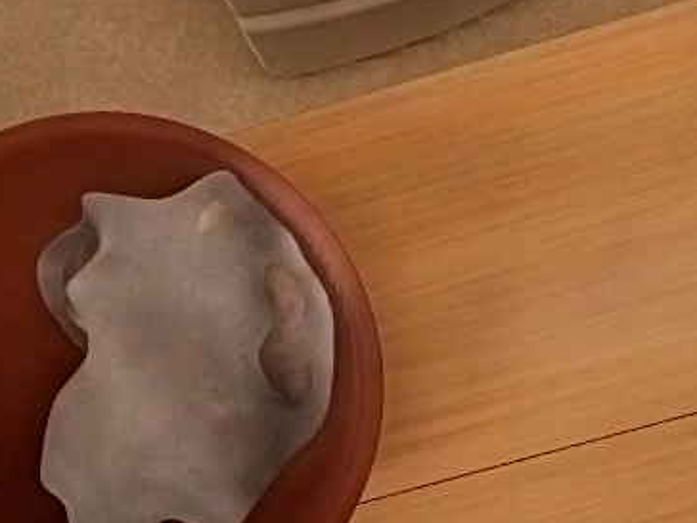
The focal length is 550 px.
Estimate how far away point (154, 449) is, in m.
0.145
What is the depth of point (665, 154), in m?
0.197
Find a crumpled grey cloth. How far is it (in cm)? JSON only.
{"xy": [203, 443], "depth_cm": 14.0}
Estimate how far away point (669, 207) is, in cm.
19.8
